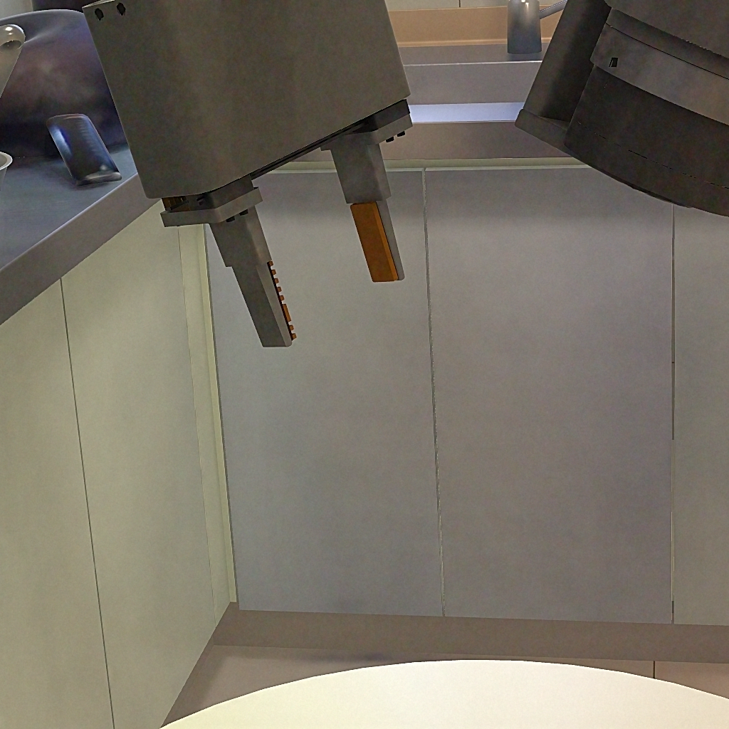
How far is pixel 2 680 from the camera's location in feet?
4.90

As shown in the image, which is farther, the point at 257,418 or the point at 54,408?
the point at 257,418

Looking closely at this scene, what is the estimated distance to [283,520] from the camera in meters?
2.19

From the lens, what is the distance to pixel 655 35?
1.734ft

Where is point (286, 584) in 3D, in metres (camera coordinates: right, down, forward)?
(-0.103, 0.292, 2.222)

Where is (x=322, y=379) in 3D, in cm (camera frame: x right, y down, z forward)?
(-5.3, 1.8, 211.8)

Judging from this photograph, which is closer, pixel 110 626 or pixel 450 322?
pixel 110 626

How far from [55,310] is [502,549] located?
2.533 ft

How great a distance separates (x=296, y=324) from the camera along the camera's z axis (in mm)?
2100

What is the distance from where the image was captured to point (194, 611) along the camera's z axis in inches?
81.96

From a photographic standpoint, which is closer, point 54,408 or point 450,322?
point 54,408

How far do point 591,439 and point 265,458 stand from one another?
0.42 m

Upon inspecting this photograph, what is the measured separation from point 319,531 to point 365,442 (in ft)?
0.47

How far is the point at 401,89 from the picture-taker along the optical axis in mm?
756

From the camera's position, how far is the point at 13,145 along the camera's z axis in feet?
6.17

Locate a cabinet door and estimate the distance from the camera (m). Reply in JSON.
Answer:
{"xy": [567, 434], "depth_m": 2.083}

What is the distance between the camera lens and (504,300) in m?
2.04

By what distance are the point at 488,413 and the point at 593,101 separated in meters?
1.55
